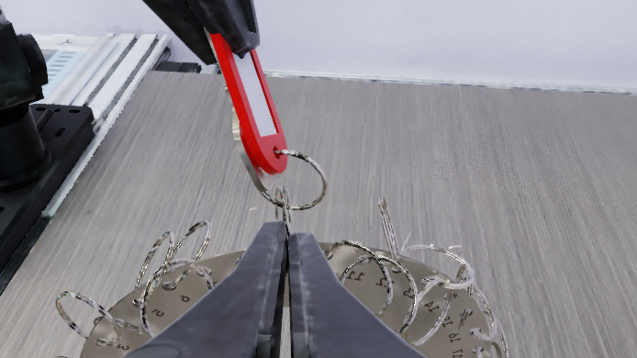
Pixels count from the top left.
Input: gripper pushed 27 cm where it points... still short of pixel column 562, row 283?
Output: Nope.
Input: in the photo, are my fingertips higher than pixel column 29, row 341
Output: Yep.
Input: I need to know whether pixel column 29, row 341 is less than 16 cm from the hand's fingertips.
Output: Nope.
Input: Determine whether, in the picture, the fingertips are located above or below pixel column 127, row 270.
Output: Above.
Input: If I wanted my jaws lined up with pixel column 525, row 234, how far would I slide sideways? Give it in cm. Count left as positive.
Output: -18.7
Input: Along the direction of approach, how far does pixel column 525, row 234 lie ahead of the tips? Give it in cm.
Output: 17.1
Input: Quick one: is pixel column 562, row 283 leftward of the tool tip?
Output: Nope.
